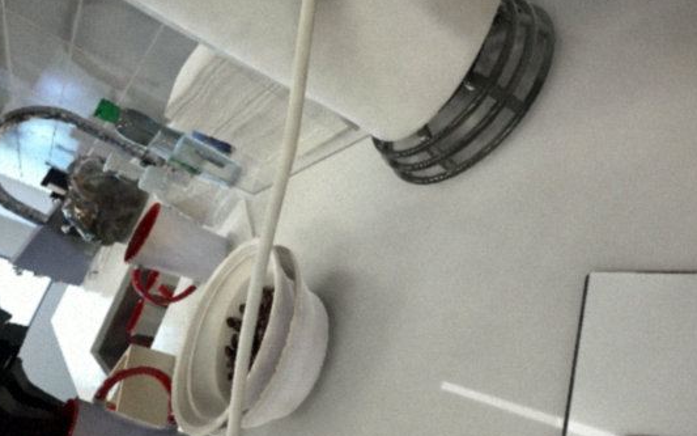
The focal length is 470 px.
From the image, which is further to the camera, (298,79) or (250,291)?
(250,291)

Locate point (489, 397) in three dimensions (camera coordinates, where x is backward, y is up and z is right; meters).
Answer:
(-0.246, -0.093, 0.073)

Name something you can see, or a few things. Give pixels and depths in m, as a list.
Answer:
- wire stand (514,102): 0.305 m
- white cable (253,309): 0.268 m
- red white mug (202,246): 0.643 m

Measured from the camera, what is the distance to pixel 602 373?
0.661 ft

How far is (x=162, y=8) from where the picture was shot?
0.280 meters

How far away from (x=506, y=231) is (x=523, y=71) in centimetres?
10.5

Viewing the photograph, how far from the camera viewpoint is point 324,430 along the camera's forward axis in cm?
34.3

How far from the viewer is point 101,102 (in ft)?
2.273

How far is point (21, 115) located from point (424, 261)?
37.46 inches

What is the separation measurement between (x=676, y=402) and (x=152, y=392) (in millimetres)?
591

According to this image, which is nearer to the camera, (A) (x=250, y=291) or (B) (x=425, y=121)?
(A) (x=250, y=291)

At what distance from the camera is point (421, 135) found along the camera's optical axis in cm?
32.9

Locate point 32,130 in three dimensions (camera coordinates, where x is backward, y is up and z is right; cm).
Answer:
(-141.6, 26.0, -93.7)

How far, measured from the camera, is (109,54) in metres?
0.795

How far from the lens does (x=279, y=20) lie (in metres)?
0.266

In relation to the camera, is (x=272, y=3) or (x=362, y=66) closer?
(x=272, y=3)

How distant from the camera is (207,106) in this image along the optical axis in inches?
21.38

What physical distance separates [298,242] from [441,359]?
25.4 cm
